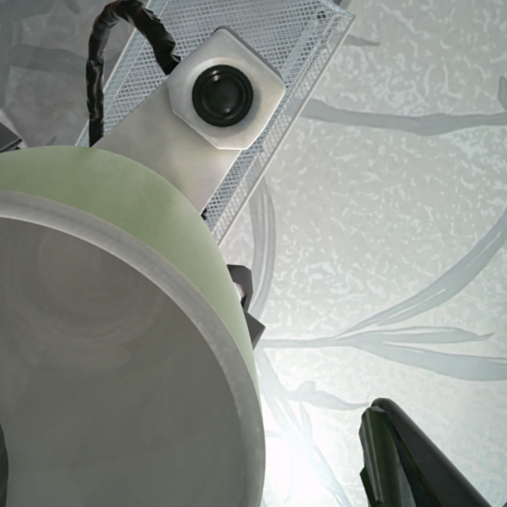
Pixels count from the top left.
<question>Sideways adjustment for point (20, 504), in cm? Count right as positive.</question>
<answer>-3.7</answer>
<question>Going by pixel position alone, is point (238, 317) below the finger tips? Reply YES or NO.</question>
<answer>NO.</answer>
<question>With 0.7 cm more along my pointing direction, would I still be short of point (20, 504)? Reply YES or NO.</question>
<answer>YES.</answer>
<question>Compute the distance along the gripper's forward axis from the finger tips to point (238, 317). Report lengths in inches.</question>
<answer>0.5</answer>
